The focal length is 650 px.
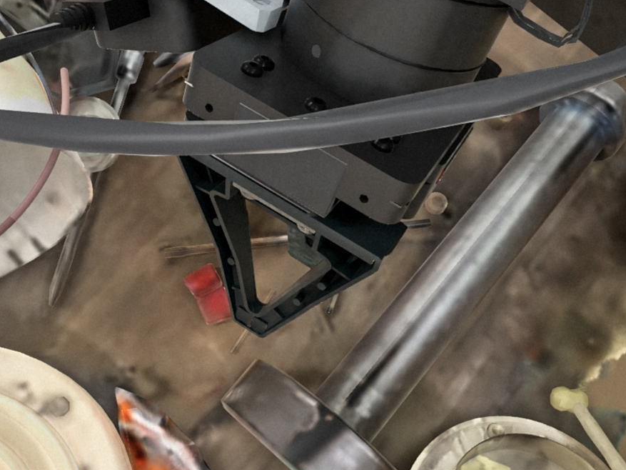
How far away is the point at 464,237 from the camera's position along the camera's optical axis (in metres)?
0.332

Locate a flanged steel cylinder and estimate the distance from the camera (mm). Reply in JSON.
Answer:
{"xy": [347, 403], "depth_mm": 299}

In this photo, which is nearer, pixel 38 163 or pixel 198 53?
pixel 198 53

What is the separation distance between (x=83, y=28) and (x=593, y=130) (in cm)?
27.4

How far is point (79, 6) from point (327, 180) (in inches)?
3.65

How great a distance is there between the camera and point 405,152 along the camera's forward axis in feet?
0.529

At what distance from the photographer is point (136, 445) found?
31.9cm

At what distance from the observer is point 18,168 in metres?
0.359

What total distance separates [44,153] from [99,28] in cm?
17.8

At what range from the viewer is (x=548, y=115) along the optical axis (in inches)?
14.68

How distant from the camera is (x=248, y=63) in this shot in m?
0.164

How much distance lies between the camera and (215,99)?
162 millimetres

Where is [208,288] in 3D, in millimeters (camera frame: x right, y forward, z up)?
(-57, 353, -29)

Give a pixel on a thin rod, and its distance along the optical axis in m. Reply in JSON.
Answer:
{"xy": [203, 248], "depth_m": 0.364}

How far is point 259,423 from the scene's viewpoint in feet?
0.888

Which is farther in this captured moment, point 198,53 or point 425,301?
point 425,301

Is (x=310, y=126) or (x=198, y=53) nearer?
(x=310, y=126)

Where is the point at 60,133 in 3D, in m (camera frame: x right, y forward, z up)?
(-0.037, 0.097, 0.015)

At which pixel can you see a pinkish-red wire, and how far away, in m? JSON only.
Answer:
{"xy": [46, 172], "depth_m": 0.277}

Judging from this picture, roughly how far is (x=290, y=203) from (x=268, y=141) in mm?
88
